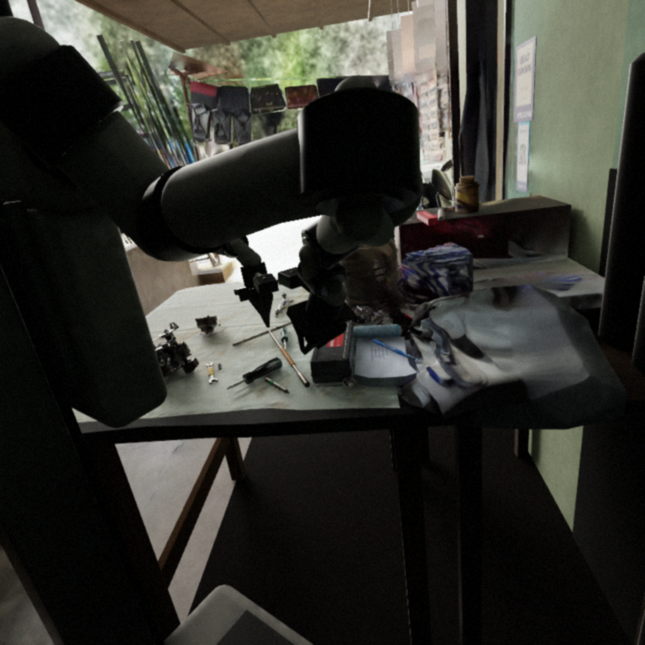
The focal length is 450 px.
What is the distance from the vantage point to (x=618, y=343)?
2.757 ft

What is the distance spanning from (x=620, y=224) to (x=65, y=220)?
2.820 feet

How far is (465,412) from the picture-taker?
27.13 inches

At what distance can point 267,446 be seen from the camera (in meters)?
2.047

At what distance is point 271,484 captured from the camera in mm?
1810

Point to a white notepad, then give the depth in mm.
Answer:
[388,373], 838 mm

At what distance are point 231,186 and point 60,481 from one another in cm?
44.8

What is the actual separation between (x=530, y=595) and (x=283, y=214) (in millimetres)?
1386

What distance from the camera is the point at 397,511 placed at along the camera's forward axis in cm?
159.2

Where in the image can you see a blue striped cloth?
(445, 263)

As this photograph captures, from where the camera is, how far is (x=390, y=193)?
0.298m

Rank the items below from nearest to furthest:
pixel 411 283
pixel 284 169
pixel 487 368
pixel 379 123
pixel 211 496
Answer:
pixel 379 123 < pixel 284 169 < pixel 487 368 < pixel 411 283 < pixel 211 496

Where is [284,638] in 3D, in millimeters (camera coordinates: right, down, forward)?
(-88, 725, 1020)

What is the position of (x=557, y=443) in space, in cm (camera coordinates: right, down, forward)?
(78.0, 40.3, 148.0)

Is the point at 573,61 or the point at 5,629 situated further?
the point at 5,629

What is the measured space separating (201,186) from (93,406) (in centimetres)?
36.3

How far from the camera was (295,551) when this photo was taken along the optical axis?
1.492 meters

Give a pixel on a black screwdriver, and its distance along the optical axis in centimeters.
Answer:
[271, 364], 93.5 centimeters

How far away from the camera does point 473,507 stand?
832mm

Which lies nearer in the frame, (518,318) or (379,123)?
(379,123)

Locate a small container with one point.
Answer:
(465, 193)
